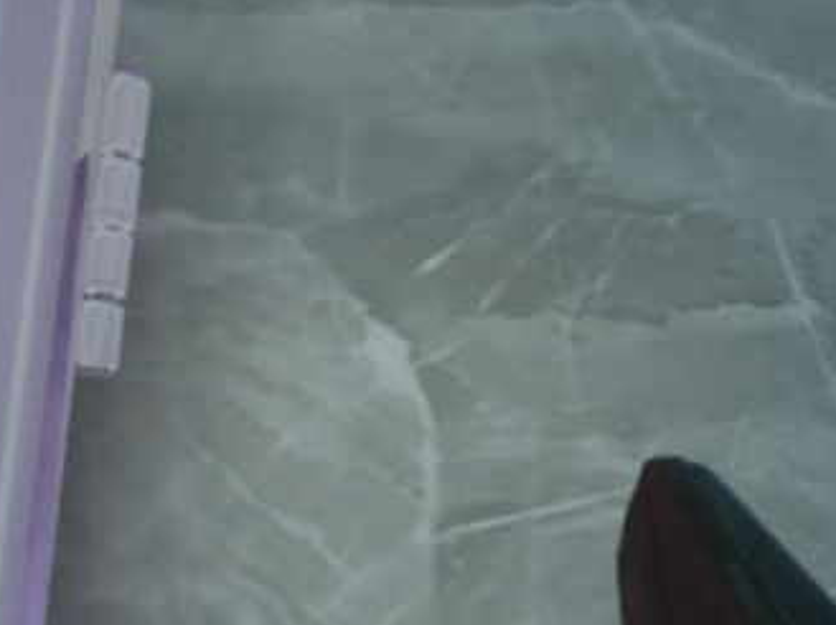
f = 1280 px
Query: From the fingertips, how far forward (along the gripper axis) is the spot at column 806, row 194 in centimeters?
Result: Looks like 18.4 cm.
Query: you're the gripper. is the spot at column 395, row 227 less than 48 cm from your fingertips? (yes/no)
Result: yes
Query: In the left-right direction, how far is the spot at column 806, row 194 from the fingers in centimeters?
Result: 13.1 cm right, more or less.
